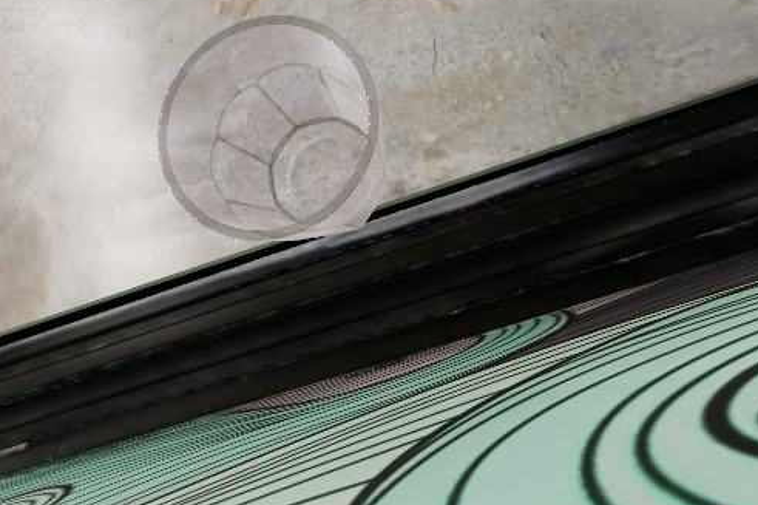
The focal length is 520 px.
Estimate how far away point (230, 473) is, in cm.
15.9
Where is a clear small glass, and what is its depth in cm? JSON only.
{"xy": [300, 162], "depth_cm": 26.8}
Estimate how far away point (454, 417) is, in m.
0.136
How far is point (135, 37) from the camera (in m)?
0.313
